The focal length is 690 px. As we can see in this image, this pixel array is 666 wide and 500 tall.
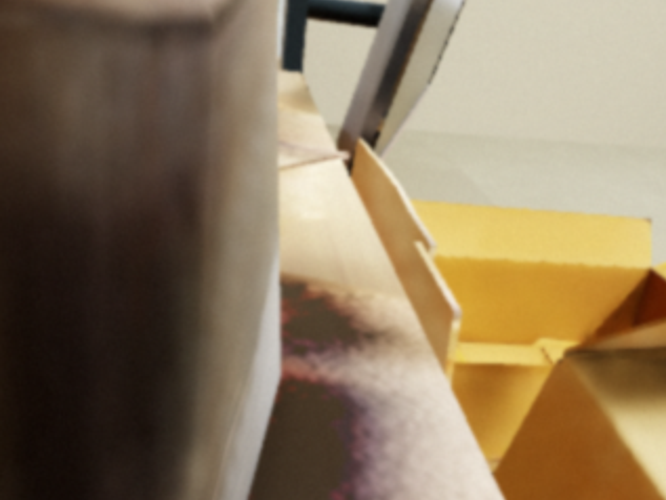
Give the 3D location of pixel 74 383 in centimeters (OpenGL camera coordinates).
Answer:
(-3.3, -1.7, -8.7)

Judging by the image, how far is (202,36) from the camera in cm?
7.9

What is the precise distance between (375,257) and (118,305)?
289mm

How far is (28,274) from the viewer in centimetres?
7.9

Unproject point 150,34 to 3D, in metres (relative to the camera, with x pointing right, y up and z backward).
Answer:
(-0.019, 0.022, -0.073)

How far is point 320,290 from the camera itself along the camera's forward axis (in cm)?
32.8

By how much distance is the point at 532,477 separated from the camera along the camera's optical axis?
55.7 cm

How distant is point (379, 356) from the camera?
28.1 cm

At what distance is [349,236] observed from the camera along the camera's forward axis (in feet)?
1.286

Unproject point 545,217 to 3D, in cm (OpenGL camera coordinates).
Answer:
(35.5, 5.2, -117.7)

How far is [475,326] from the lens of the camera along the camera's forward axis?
1.164 m

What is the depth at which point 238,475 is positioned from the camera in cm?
17.8

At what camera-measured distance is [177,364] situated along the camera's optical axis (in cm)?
9.5
